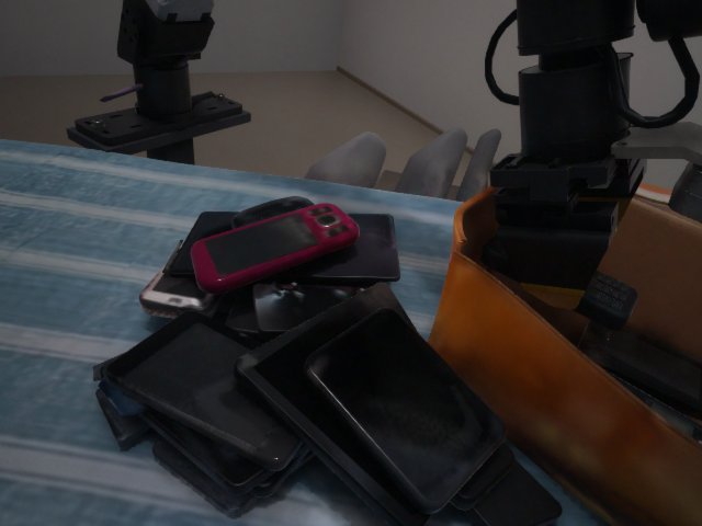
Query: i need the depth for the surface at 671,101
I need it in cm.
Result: 125.9 cm
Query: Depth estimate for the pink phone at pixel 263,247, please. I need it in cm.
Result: 30.7 cm
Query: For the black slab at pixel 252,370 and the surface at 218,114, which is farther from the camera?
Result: The surface at 218,114
